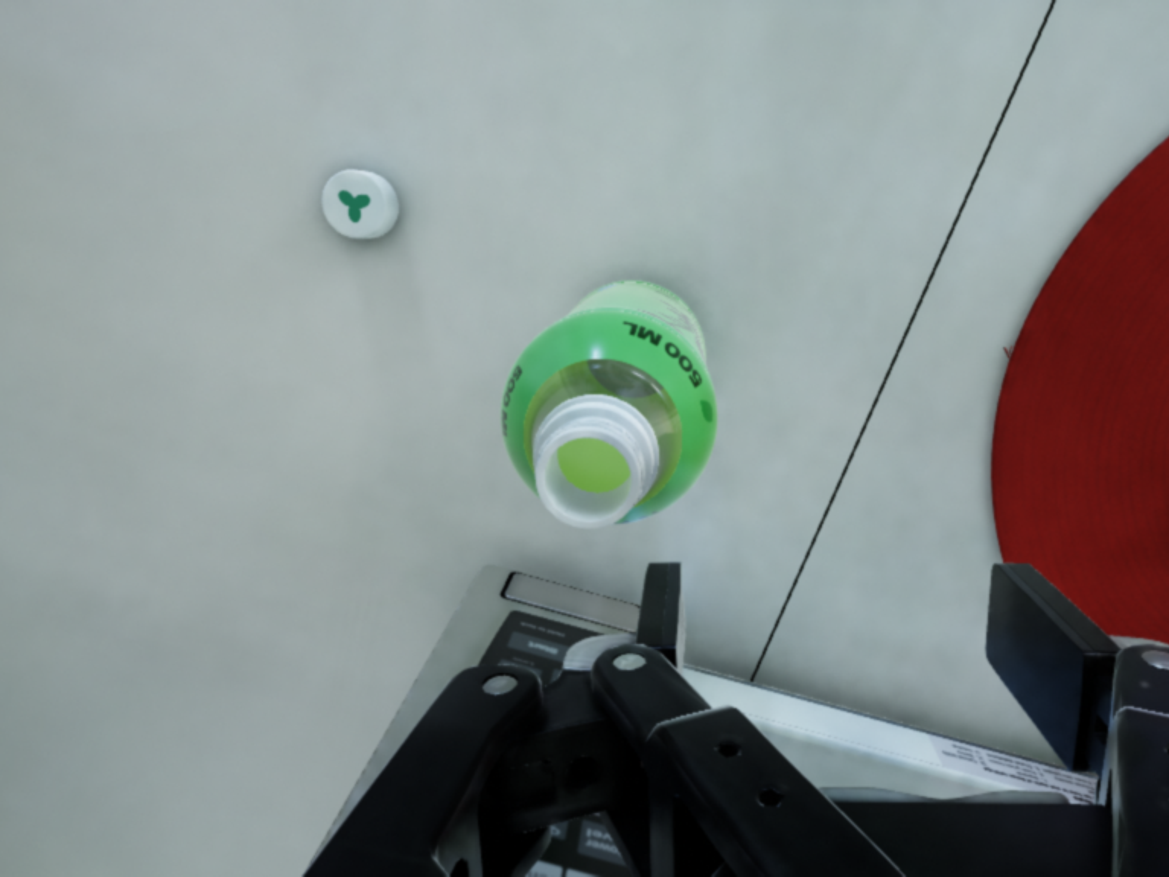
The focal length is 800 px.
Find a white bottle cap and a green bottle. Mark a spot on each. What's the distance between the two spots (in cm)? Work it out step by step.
White bottle cap: pixel (373, 216), depth ~ 35.5 cm
Green bottle: pixel (602, 378), depth ~ 21.5 cm
Offset across the image ~ 13.9 cm
Depth offset = 35.5 - 21.5 = 14.0 cm
Distance = sqrt(offset across the image**2 + depth offset**2) = sqrt(13.9**2 + 14.0**2) = 19.7 cm
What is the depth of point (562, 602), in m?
0.362
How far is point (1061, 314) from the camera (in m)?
0.372
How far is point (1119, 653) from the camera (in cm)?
11.8
